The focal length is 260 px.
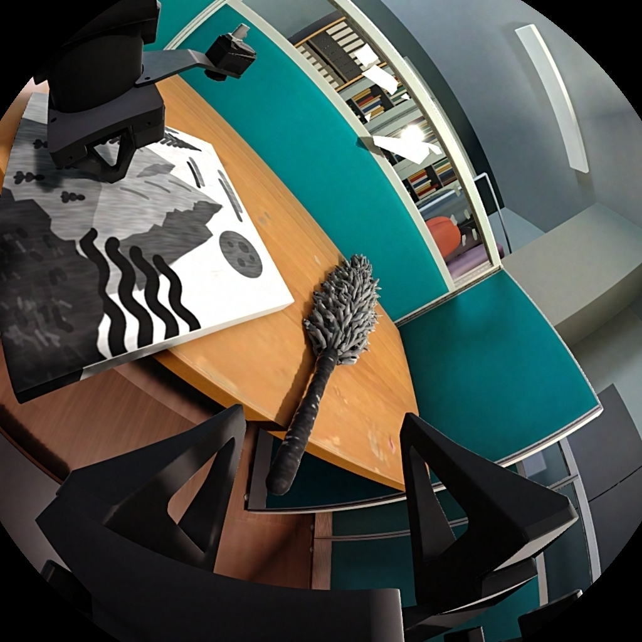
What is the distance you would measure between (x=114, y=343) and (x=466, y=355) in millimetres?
807

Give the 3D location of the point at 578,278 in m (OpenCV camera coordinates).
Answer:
(1.577, -0.263, 1.020)

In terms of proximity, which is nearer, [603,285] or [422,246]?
[422,246]

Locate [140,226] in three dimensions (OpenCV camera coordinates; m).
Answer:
(-0.145, -0.076, 0.166)

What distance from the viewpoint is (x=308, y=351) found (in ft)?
1.139

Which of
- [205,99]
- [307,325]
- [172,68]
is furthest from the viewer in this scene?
[205,99]

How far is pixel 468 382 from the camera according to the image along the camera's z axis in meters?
0.638

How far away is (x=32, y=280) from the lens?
0.079m

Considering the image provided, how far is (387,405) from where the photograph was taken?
50.2 cm

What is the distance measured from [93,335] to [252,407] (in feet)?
0.489

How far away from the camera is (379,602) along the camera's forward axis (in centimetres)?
2.1

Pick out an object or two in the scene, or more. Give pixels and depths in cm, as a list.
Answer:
- white paper sheet (417, 152): 54.6 cm
- white paper note (382, 75): 44.5 cm

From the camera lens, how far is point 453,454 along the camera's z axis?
61mm

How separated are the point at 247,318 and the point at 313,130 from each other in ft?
1.854

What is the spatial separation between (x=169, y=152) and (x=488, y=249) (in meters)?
0.921

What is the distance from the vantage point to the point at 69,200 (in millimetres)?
109

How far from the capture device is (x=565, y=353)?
0.469 metres

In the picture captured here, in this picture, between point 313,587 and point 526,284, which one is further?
point 526,284
